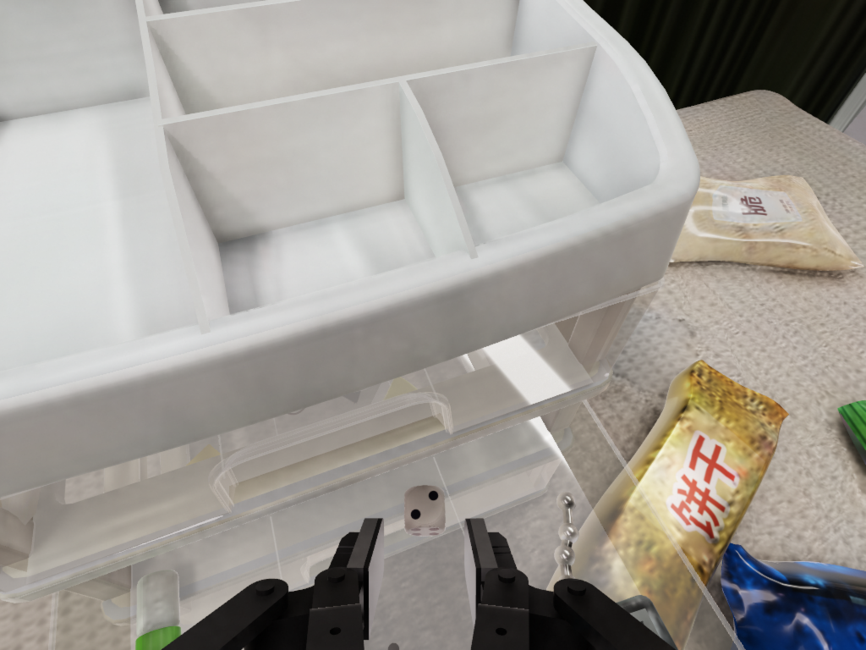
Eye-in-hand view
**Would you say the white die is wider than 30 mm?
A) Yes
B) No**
B) No

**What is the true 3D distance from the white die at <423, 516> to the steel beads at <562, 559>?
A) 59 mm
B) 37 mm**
A) 59 mm

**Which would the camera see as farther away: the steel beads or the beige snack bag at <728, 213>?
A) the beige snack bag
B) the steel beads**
A) the beige snack bag

